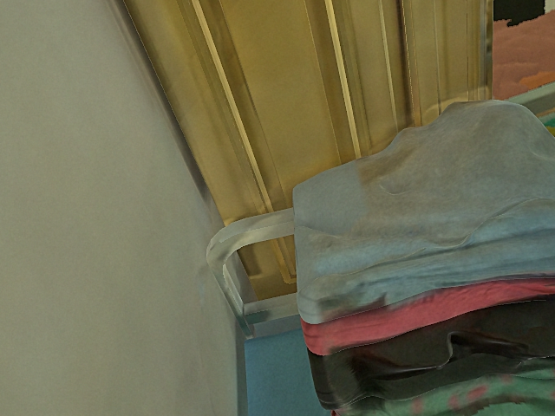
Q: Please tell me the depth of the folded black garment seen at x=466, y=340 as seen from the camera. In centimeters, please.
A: 46.3
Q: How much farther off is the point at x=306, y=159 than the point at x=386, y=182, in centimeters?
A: 11.7
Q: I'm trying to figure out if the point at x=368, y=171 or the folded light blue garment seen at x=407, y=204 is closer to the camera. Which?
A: folded light blue garment seen at x=407, y=204
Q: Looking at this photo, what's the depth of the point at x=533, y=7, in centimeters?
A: 57.3
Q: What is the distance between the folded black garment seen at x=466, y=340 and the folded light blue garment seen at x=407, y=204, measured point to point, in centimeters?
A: 14.1
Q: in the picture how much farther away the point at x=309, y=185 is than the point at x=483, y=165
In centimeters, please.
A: 14.8
